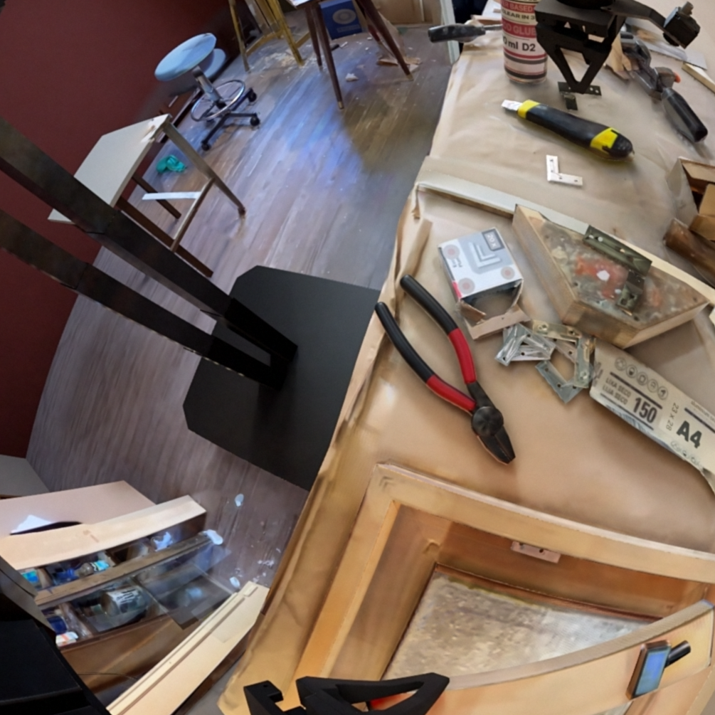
Distance from camera: which is greater, the mottled triangular box at (583, 284) or point (195, 349)?

point (195, 349)

Distance from camera: which is greater, the brown wooden handle at (710, 257) or point (260, 432)?

point (260, 432)

Report the depth value at the printed beige paper strip at (629, 391). Measure in cm. Just the number.

25.1

What is the depth value of point (301, 671)? Measure in cm. Just the number.

19.5

The printed beige paper strip at (629, 391) from the mottled triangular box at (583, 284), distance? Measure in cm. Just the number.

9.7

What's the camera depth reading for point (327, 700)? Measure in cm. Just the number.

11.9

